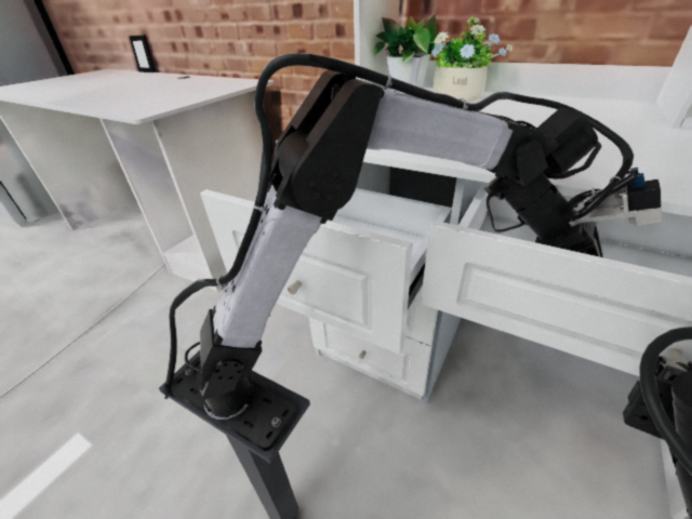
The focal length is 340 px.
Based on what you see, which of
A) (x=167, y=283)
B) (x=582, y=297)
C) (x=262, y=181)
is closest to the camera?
(x=262, y=181)

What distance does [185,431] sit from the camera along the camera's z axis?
102.4 cm

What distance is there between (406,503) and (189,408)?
0.641 metres

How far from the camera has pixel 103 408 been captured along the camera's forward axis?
109.8 cm

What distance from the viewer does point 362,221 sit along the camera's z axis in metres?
0.857

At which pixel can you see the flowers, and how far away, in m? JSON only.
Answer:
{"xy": [460, 76], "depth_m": 0.931}

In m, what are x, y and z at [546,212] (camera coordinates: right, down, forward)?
(0.267, -0.063, 0.458)

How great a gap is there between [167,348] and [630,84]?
164.1 cm

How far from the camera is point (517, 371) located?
3.717 ft

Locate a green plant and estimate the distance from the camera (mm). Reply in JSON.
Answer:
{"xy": [424, 37], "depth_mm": 871}

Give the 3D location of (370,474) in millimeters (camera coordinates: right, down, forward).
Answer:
(64, 568, 909)

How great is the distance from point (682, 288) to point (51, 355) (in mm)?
1750

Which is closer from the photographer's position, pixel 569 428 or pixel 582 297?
pixel 582 297

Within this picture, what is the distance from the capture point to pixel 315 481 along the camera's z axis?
90.1 centimetres

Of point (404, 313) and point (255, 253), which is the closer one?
point (255, 253)

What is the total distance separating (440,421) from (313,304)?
2.131ft

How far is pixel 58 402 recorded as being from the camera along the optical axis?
3.677 ft

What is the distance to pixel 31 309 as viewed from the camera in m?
1.484

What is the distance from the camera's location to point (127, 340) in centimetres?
132.1
